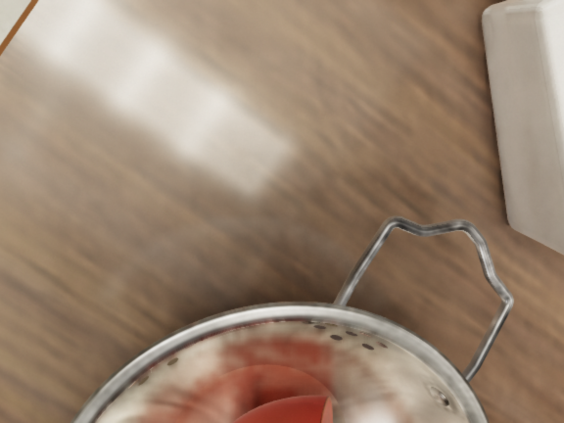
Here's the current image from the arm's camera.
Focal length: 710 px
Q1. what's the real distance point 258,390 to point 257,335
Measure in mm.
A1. 19

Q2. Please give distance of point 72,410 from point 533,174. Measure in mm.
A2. 124

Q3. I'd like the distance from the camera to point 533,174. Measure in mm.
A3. 164

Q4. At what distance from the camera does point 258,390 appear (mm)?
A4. 178

